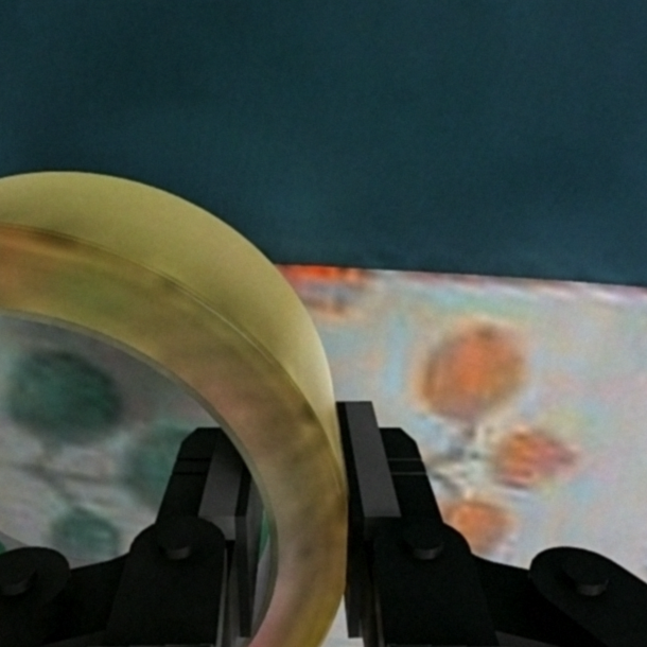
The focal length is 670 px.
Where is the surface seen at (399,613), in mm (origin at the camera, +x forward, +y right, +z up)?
(73, 8, -32)

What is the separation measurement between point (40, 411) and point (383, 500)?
0.120 metres

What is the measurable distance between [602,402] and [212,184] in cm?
11.7

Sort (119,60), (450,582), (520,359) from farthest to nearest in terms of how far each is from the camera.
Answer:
(520,359), (119,60), (450,582)

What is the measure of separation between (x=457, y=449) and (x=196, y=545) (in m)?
0.116

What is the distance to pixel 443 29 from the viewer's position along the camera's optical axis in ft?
0.484

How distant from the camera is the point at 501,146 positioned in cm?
15.7

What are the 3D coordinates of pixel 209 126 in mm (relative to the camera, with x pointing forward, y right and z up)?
(153, -26, 45)

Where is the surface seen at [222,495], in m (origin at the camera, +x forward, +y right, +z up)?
(0.094, -0.014, -0.025)

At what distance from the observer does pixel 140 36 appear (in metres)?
0.146

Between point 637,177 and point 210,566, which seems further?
point 637,177

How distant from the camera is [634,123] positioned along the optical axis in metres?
0.156

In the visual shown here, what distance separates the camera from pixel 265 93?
0.496 feet

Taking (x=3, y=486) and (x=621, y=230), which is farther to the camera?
(x=3, y=486)

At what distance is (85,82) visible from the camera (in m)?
0.149

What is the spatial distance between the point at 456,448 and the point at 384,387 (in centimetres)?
2.8

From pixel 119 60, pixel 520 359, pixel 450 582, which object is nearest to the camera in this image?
pixel 450 582

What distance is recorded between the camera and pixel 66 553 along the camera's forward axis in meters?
0.196

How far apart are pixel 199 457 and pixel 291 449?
24mm

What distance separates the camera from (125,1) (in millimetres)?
143

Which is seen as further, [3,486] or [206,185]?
[3,486]

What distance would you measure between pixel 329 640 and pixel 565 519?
3.27 inches

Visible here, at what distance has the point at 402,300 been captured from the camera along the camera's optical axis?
0.555ft
